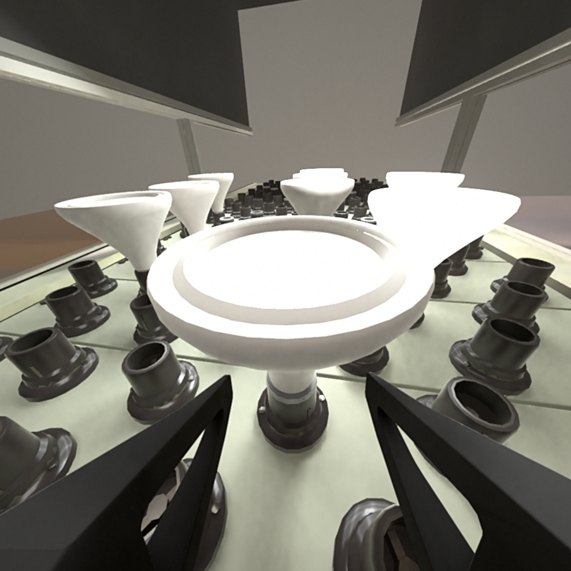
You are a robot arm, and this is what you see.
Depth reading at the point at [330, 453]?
Along the camera's viewing axis, the point at [330, 453] is 15.3 centimeters out.
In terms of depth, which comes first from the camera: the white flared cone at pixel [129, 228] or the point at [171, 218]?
Weighing the white flared cone at pixel [129, 228] against the point at [171, 218] for camera distance, the nearer is the white flared cone at pixel [129, 228].
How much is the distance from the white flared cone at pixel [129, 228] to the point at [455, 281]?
The actual distance between the white flared cone at pixel [129, 228] and the point at [455, 281] is close to 48.0 centimeters.
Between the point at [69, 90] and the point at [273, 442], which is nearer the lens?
Of the point at [273, 442] and the point at [69, 90], the camera is closer to the point at [273, 442].
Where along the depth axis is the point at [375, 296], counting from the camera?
The distance from the camera to the point at [375, 296] comes out to 6.6 centimeters.
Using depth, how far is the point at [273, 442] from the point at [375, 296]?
The direct distance between the point at [273, 442] and the point at [375, 296] works out to 14.8 centimeters.
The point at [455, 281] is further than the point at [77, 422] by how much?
The additional distance from the camera to the point at [455, 281], beyond the point at [77, 422], is 16.9 centimeters.
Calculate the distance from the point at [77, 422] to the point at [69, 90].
The straight-line distance between the point at [77, 422] and the point at [69, 90] is 65.9 centimeters.
